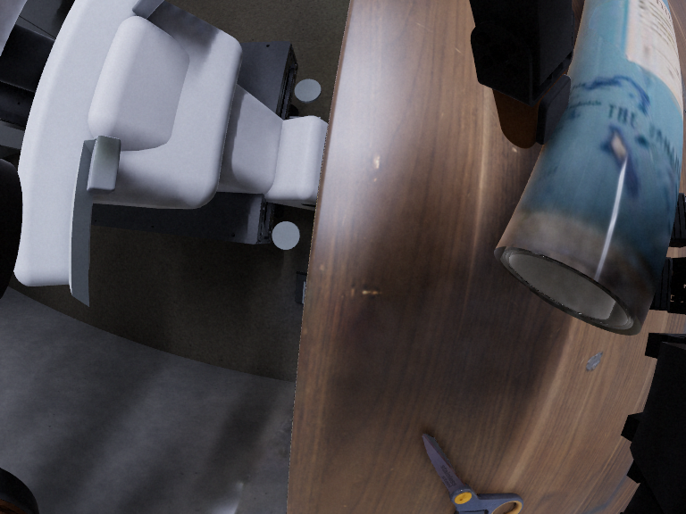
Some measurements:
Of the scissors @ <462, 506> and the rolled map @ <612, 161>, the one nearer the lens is the rolled map.
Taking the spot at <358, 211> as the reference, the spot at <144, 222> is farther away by 473 millimeters.
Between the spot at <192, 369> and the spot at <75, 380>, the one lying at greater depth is the spot at <192, 369>.
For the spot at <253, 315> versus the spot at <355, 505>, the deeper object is the spot at <253, 315>.
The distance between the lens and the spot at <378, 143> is 187 millimeters.
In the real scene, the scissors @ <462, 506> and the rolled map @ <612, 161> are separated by 295 millimeters, point to point.
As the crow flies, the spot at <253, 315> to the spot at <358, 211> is 994 millimeters.
